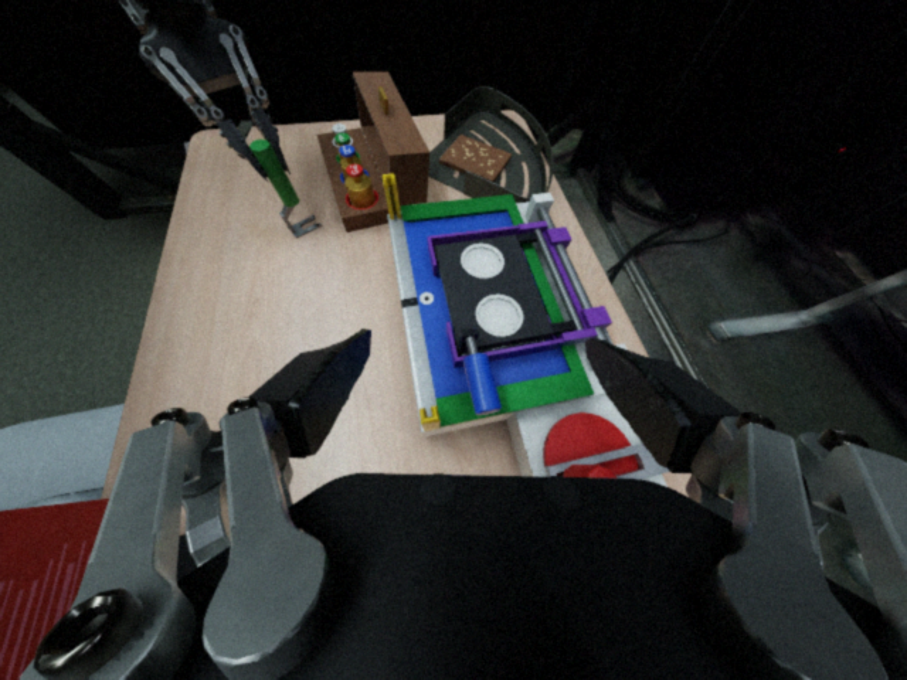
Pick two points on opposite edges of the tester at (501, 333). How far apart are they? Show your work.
Real size ≈ 20.4 cm
Edges: (408, 348), (610, 317)
Size in the image = sqrt((610 - 408)^2 + (348 - 317)^2) = 204 px
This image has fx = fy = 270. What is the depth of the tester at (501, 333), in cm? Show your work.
Distance from the camera = focal length * real size / size in the image = 270 * 20.4 / 204 = 27.0 cm
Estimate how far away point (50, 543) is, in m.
0.179
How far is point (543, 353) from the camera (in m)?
0.277
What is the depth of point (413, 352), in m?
0.273
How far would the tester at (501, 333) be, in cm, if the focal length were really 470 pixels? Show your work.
Distance from the camera = focal length * real size / size in the image = 470 * 20.4 / 204 = 47.0 cm
